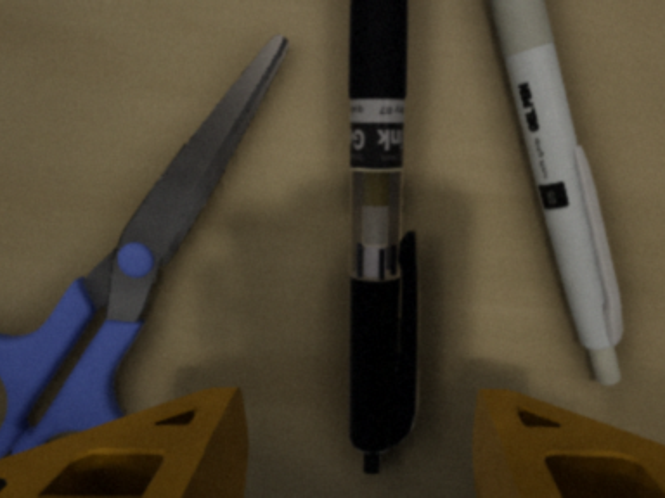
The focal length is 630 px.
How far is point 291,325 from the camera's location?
15.7 cm

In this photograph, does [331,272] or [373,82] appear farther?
[331,272]

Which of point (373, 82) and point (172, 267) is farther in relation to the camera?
point (172, 267)

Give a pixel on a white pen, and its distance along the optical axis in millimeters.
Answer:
(523, 63), 130 millimeters

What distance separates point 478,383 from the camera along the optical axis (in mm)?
156

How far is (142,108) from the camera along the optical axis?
0.15 m

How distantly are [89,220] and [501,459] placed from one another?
0.386 feet

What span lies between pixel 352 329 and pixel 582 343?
0.178 feet

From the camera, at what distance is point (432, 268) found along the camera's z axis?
0.15 m

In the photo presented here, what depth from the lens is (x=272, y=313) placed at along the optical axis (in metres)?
0.16

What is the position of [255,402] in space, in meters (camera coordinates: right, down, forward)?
(-0.020, 0.039, 0.161)

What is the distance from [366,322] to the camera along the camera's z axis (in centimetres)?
14.3

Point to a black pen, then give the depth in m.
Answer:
(397, 265), 0.142 m

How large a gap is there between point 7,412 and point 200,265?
0.201ft

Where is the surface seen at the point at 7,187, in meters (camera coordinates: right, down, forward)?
(-0.079, -0.015, 0.155)

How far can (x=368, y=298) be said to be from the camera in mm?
141

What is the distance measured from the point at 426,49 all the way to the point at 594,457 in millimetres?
98

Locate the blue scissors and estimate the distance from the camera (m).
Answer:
(148, 242), 0.150 m

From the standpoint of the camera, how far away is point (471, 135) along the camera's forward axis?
0.14 m
